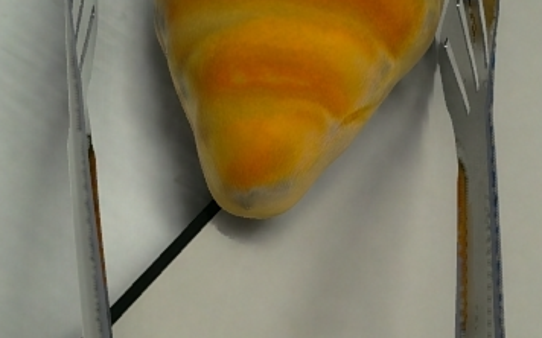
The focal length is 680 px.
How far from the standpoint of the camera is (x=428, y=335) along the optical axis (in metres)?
0.193

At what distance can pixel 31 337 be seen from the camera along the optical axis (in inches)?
6.89

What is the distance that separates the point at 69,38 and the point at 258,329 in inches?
3.29

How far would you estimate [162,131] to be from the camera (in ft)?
0.684

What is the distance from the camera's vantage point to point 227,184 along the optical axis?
168mm

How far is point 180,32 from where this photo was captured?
0.181 m

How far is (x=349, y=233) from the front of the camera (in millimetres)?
197

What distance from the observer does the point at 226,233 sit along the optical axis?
0.591 feet

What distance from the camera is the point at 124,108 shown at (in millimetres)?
208

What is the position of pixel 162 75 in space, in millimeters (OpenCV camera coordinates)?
(-34, -29, 216)

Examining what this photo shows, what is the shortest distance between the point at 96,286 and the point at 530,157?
16.8cm

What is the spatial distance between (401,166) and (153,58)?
85mm

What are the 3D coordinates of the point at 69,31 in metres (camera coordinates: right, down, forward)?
(-0.044, -0.029, 0.152)

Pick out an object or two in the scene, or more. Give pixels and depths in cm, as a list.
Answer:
- yellow orange croissant [282, 90]: 16.4 cm
